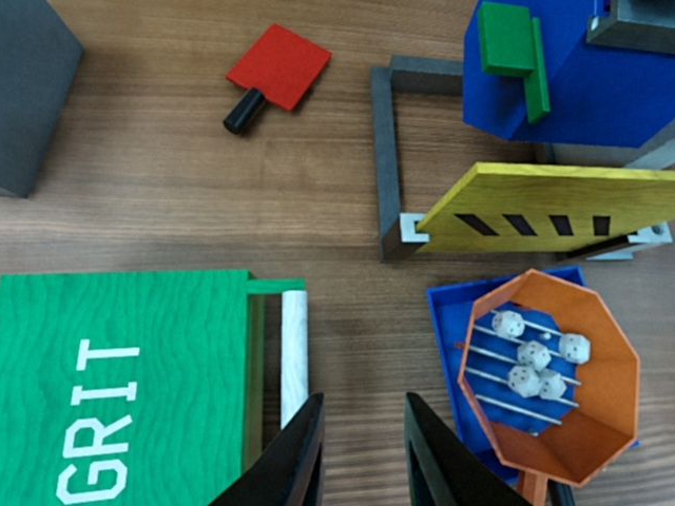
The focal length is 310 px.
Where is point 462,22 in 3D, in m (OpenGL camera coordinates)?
(0.153, 0.279, -0.359)

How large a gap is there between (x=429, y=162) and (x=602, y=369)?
23.4 centimetres

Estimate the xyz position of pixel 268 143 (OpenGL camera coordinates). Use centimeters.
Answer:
(-6.4, 10.4, -29.8)

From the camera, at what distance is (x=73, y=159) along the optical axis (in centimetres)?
28.0

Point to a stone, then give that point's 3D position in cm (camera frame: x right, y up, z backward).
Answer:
(556, 384), at (16.7, -10.0, -22.0)

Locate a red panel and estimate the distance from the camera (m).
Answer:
(296, 67), 0.314 m

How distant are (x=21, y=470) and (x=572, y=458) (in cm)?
32.7

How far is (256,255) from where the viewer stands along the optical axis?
0.889ft

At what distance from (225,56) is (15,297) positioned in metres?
0.27

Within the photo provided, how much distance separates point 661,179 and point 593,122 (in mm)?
48

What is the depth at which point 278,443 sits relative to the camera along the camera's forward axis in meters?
0.07

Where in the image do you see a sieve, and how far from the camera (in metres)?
[589,419], 0.225 metres

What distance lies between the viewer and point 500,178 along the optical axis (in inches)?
5.34

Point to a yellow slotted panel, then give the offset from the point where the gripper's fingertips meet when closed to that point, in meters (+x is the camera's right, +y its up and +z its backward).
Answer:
(571,207), offset (0.130, 0.074, -0.081)

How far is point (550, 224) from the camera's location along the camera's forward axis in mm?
200

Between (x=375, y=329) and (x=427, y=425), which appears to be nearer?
(x=427, y=425)

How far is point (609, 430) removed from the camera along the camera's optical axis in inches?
8.36

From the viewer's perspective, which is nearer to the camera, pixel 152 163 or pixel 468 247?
pixel 468 247

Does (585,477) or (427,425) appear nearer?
(427,425)

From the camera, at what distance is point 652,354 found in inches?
10.82

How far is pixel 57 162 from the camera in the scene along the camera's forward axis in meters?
0.28
